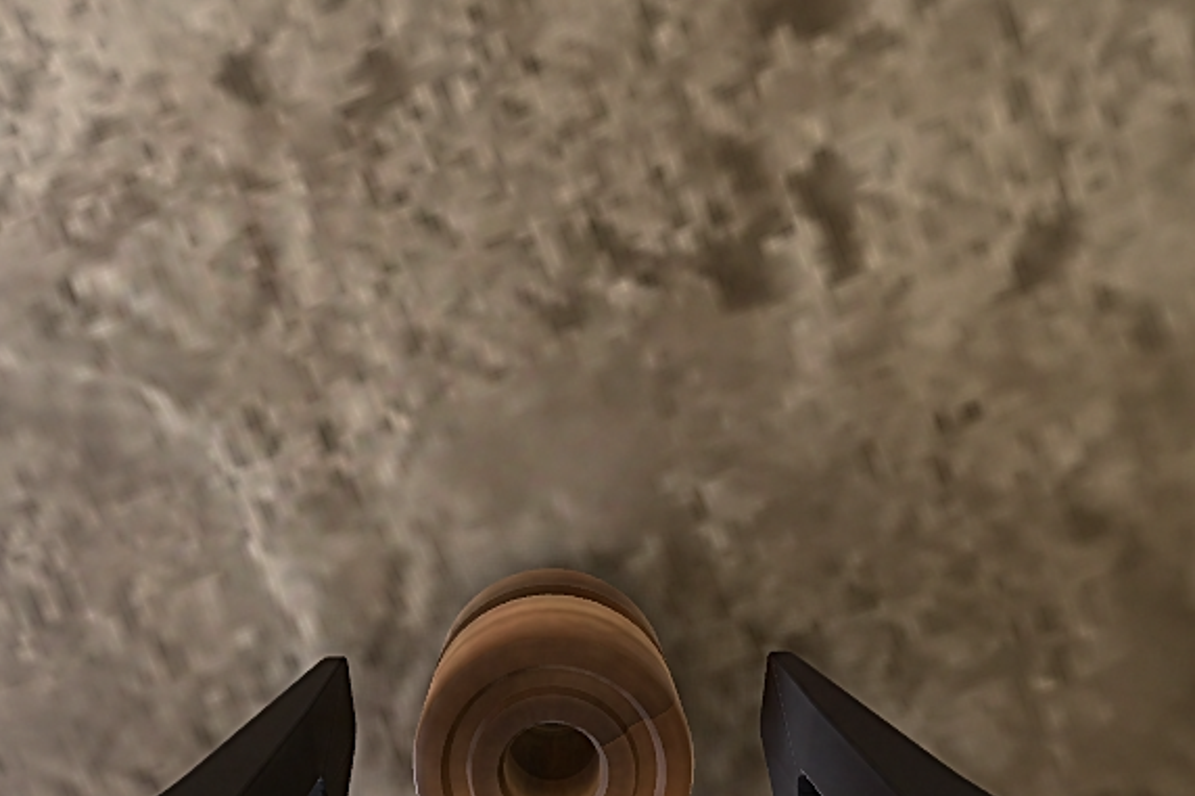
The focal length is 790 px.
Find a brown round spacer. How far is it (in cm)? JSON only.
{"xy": [556, 734], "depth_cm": 11.1}
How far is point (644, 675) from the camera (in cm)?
9.1
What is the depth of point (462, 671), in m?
0.091
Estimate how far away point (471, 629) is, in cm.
10.1
